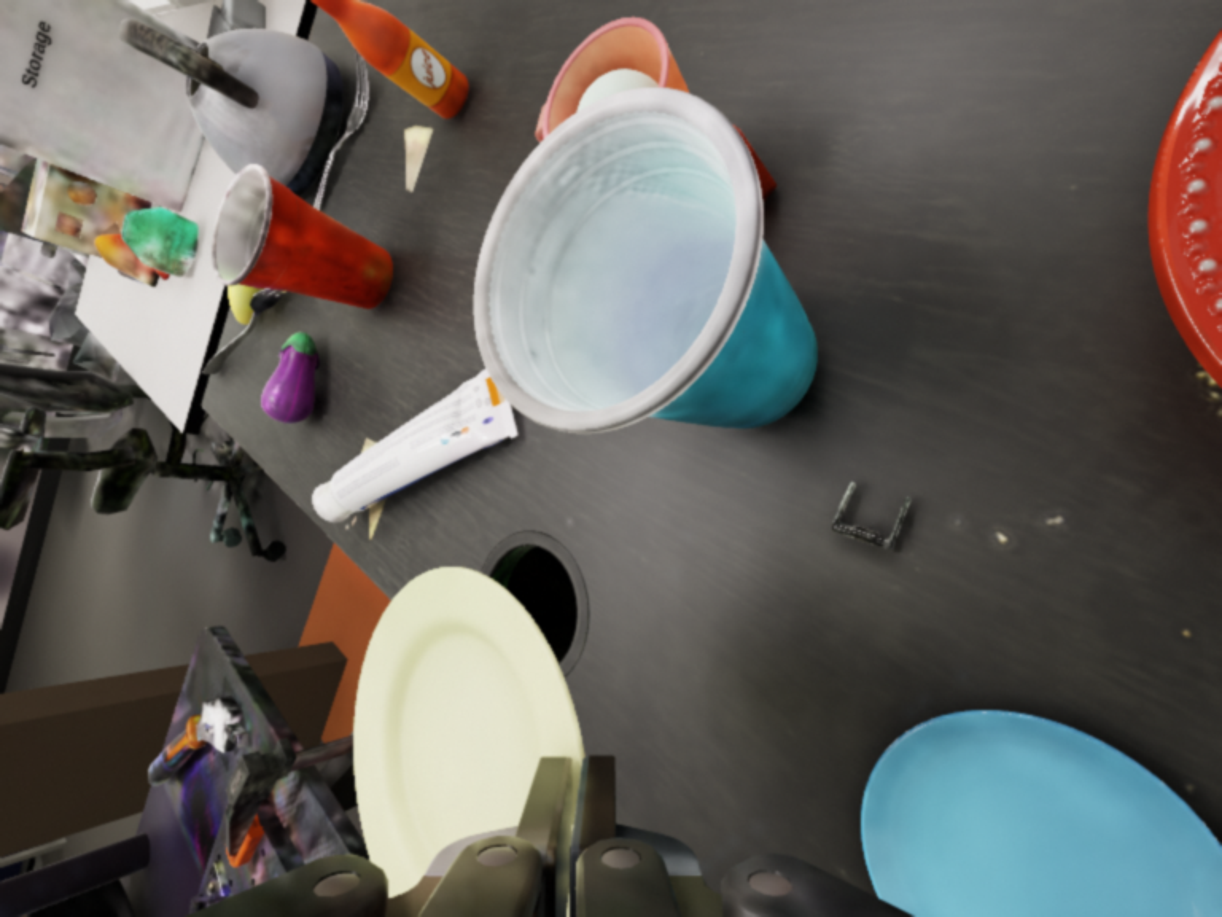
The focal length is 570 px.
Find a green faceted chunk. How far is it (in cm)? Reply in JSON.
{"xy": [143, 230], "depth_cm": 85.3}
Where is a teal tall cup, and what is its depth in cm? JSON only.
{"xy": [661, 317], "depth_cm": 25.8}
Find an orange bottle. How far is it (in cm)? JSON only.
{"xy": [390, 58], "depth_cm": 36.7}
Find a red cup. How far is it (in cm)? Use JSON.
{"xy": [250, 231], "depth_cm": 40.9}
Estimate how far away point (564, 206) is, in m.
0.197
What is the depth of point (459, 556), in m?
0.364
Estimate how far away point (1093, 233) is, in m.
0.197
